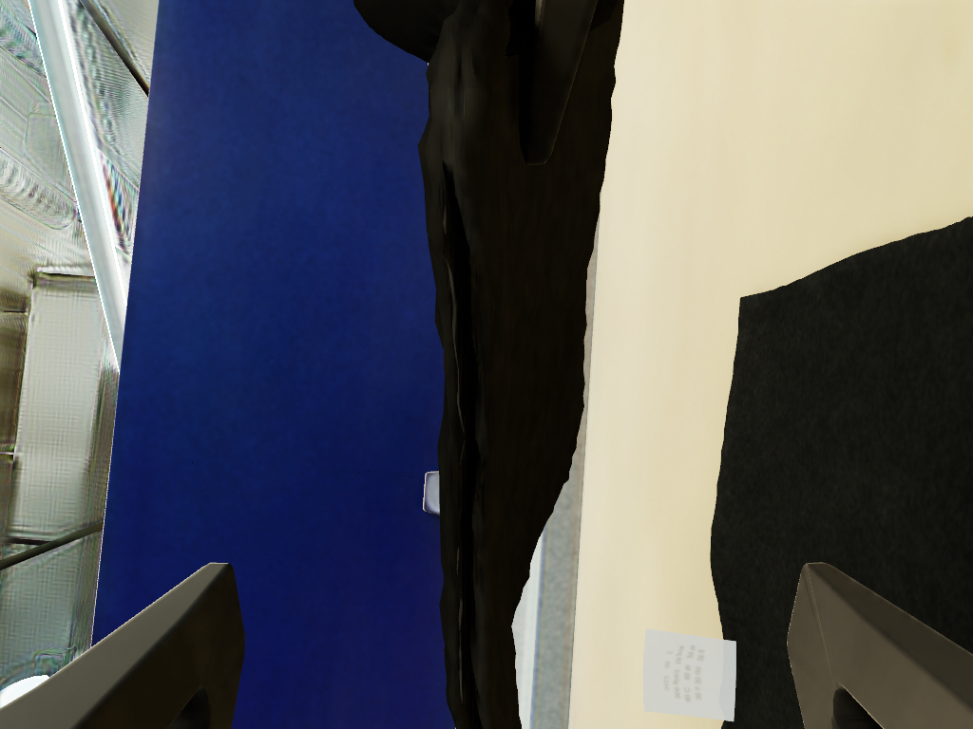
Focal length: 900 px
### Is the spot at pixel (900, 243) positioned to the left or right of the gripper in this frame?
Right

### What is the fingertip distance to the spot at pixel (541, 473) (centimeters)?
~12.3 centimetres

### How much more forward travel do the fingers need to be level with the spot at pixel (900, 243) (centimeters)?
~20.3 centimetres

### Where is the spot at pixel (869, 292) left-right relative to the gripper fingers, and how far (centimeters)?
Right: 13.4 centimetres

### Is the spot at pixel (869, 292) beyond where the jaws end up after a 43 centimetres advance along their pointing direction? (Y/N)
N

